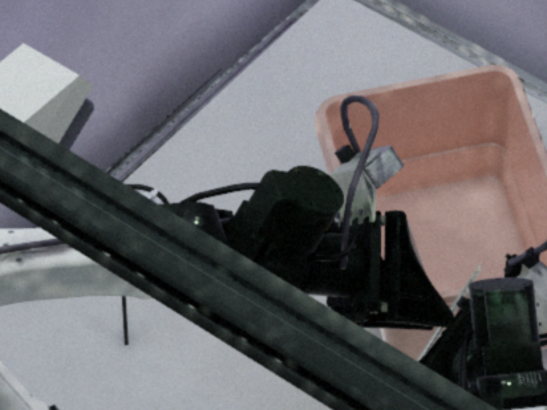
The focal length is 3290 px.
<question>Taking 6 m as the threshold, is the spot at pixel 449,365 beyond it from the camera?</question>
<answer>No</answer>
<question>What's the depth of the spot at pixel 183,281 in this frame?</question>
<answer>2.07 m</answer>
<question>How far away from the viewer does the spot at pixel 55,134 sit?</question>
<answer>2.19 m</answer>
